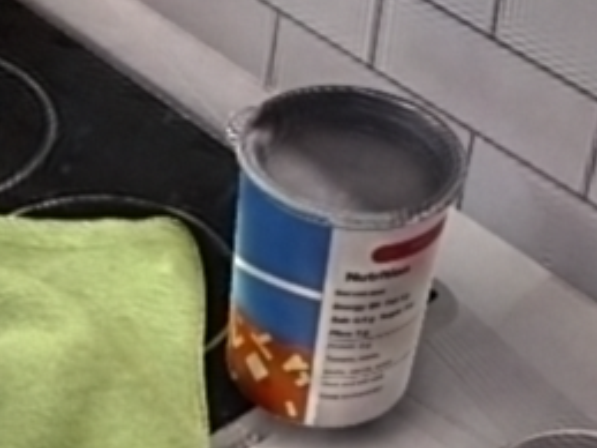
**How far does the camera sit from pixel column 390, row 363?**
about 47.6 centimetres

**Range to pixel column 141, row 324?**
about 49.6 centimetres

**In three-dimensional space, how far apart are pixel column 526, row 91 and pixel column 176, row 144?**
about 13.1 centimetres

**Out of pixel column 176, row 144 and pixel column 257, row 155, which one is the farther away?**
pixel column 176, row 144

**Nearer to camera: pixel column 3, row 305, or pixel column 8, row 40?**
pixel column 3, row 305

